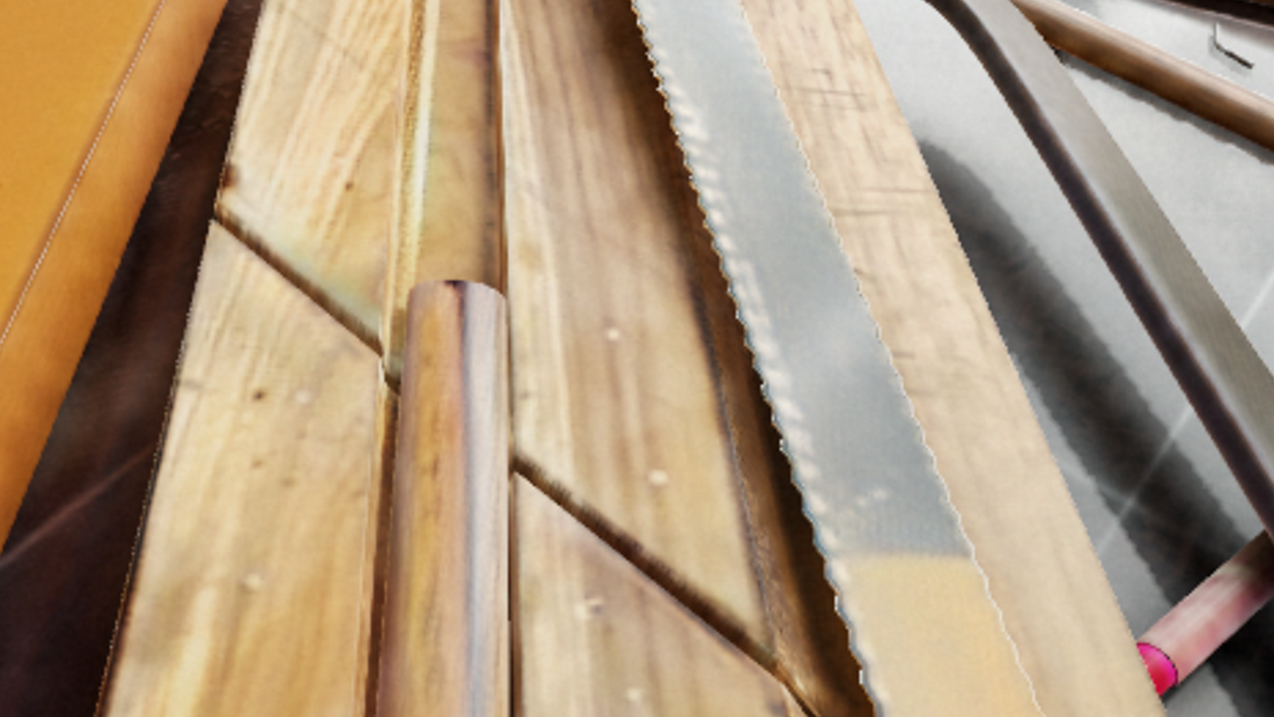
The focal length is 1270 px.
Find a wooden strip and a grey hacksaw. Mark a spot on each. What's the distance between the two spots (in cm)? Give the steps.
Wooden strip: pixel (462, 690), depth ≈ 17.1 cm
Grey hacksaw: pixel (712, 70), depth ≈ 26.6 cm
Offset across the image ≈ 11.0 cm
Depth offset = 26.6 − 17.1 = 9.5 cm
Total distance = √(offset across the image² + depth offset²) = √(11.0² + 9.5²) = 14.5 cm
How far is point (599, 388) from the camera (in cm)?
21.3
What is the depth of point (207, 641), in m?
0.175
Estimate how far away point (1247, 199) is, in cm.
32.0
